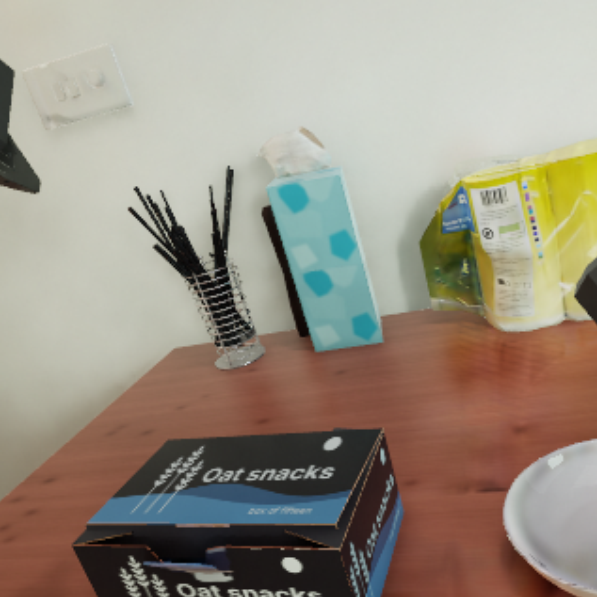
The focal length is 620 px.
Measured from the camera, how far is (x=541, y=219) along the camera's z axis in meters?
0.77

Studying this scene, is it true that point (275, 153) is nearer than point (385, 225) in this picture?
Yes

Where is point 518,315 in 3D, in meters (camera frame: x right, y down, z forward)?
(0.301, 0.024, 0.814)

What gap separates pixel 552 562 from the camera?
419 mm

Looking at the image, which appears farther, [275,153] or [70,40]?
[70,40]

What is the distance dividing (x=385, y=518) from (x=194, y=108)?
0.76m

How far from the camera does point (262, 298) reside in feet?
3.67

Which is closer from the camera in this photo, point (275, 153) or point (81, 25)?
point (275, 153)

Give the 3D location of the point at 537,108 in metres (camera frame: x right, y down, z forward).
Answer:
(0.342, -0.268, 0.866)

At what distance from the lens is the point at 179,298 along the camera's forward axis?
117.2cm

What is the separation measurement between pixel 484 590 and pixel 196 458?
270mm

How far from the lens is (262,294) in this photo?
1115 millimetres

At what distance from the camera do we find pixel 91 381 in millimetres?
1310

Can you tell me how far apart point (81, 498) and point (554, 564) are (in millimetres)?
547

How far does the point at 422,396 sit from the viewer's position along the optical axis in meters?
0.73

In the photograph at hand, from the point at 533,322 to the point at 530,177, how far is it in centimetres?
19.4

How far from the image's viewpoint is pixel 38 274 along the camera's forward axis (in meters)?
1.25
